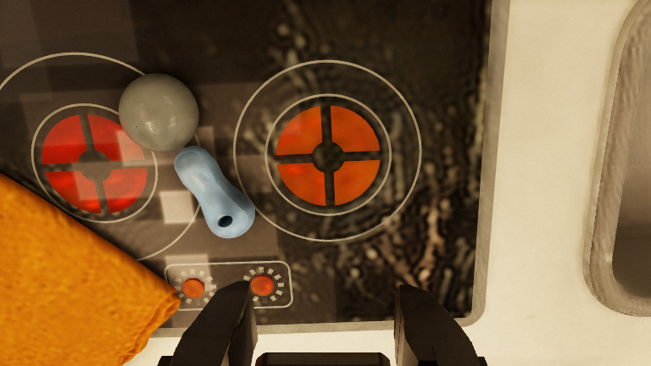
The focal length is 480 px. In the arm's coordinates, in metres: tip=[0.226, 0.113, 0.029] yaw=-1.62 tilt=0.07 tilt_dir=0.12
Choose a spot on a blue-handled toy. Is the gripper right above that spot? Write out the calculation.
Blue-handled toy: pixel (153, 107)
Where the gripper would land: (325, 219)
Gap right in the picture ≈ -0.073 m
Gap up in the picture ≈ 0.060 m
Picture right, in the arm's axes = (cos(yaw), sin(yaw)) = (cos(-1.62), sin(-1.62)) = (-0.049, -0.999)
Picture up, in the arm's axes = (-sin(yaw), cos(yaw)) = (0.999, -0.049)
Move = gap right × picture right + gap up × picture up = -0.073 × (-0.049, -0.999) + 0.060 × (0.999, -0.049) = (0.064, 0.070) m
Goal = tip + move = (0.226, 0.113) + (0.064, 0.070) = (0.290, 0.183) m
Distance to move = √(0.064² + 0.070²) = 0.095 m
Lined up (within 0.02 m)? 0.095 ≥ 0.02, so no
